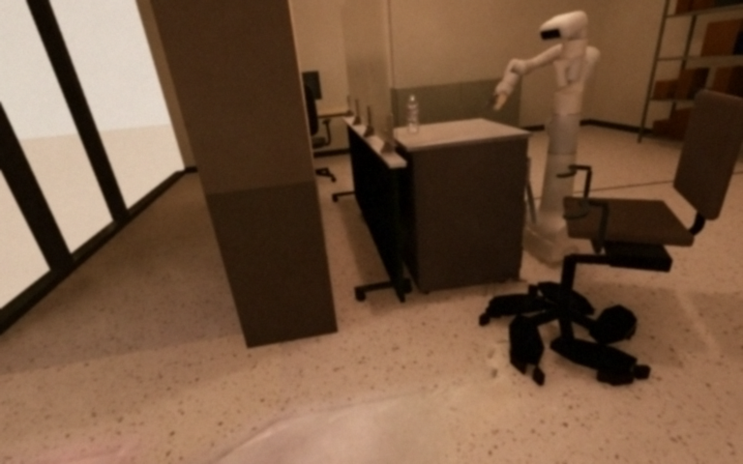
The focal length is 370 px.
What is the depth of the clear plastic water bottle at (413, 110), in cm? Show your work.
Actual size ~ 18.2 cm
Opposite edges: (413, 98), (413, 134)
Size in pixels = 134 - 98 = 36 px
Distance = focal length * actual size / size in pixels = 370 * 18.2 / 36 = 187.1 cm
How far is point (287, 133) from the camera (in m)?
1.474
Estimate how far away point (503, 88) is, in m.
2.090
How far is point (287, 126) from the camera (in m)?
1.463
